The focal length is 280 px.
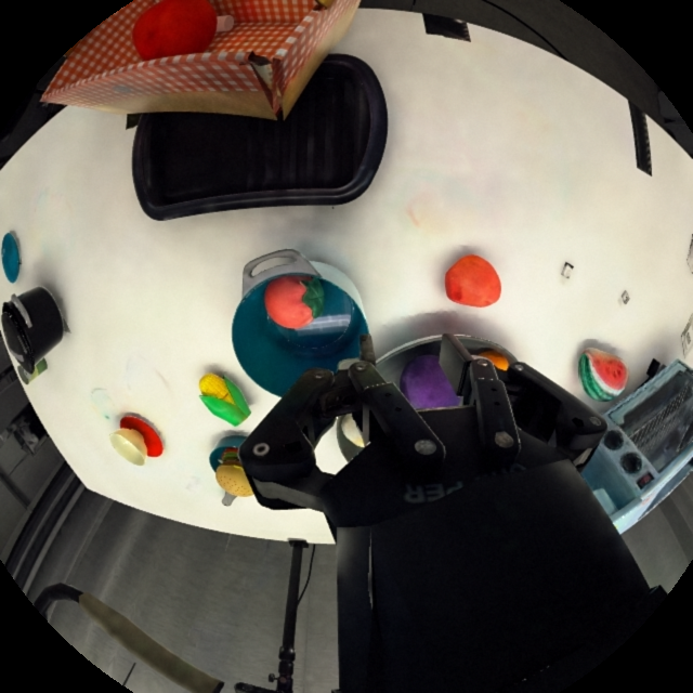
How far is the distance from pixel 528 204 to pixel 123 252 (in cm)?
47.5

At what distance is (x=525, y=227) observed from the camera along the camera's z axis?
0.244m

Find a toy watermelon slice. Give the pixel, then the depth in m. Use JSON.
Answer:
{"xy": [597, 374], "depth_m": 0.277}

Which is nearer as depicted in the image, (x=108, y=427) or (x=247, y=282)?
(x=247, y=282)

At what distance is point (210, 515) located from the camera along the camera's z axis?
50.6 cm

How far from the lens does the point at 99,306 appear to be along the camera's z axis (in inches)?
11.26

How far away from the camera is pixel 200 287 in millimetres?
279

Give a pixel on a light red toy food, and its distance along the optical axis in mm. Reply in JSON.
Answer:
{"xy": [479, 280], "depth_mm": 226}

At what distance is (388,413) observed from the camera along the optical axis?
0.087 metres

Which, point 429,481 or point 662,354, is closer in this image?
point 429,481

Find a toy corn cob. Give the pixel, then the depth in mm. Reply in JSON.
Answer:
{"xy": [234, 407], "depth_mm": 311}

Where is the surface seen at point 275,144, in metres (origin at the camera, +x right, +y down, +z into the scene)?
(-0.068, -0.192, 0.213)

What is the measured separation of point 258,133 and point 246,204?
8.0 centimetres

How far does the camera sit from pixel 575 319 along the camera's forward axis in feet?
0.951

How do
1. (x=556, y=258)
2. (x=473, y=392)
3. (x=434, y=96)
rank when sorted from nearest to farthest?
(x=473, y=392) → (x=434, y=96) → (x=556, y=258)

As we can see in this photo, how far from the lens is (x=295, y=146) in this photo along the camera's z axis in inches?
8.44

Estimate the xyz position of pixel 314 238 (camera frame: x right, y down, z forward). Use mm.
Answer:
(-31, -105, 259)

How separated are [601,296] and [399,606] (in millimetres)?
439

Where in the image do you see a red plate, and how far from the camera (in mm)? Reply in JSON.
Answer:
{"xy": [148, 432], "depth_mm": 386}

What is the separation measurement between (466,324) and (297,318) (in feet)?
0.613

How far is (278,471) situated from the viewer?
0.247 ft
